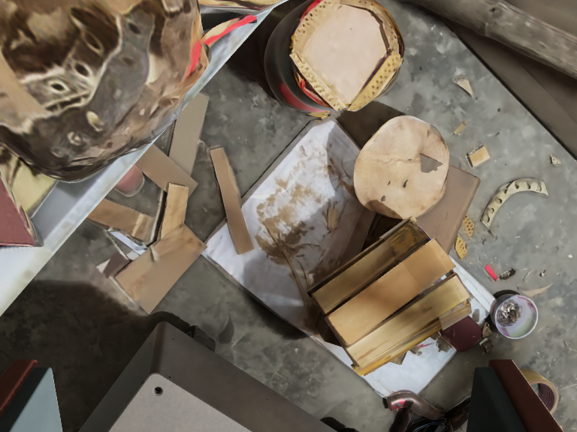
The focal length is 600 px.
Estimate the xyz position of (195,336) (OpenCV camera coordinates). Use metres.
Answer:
(-0.157, 0.203, 1.010)

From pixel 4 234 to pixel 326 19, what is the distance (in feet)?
1.780

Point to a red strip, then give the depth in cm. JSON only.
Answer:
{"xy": [209, 40], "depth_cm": 55.9}

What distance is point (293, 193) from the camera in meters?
1.124

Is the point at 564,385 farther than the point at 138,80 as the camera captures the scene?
Yes

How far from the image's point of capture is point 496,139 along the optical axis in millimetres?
1175

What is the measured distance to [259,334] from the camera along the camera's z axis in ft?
3.814

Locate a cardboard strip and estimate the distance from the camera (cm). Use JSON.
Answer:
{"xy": [192, 112], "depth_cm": 107.3}

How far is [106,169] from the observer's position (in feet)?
1.936

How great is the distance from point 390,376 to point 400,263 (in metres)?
0.388

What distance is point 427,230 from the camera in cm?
108.9

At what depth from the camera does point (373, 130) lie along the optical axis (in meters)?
1.135

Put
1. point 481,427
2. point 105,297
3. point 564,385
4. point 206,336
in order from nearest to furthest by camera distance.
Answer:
point 481,427, point 206,336, point 105,297, point 564,385

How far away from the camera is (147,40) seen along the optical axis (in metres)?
0.532

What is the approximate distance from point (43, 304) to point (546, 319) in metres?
1.002

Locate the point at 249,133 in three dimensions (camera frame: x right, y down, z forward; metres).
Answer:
(-0.071, -0.151, 1.100)

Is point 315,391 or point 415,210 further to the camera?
point 315,391

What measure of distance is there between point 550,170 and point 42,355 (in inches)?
41.14

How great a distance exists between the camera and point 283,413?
0.895 meters
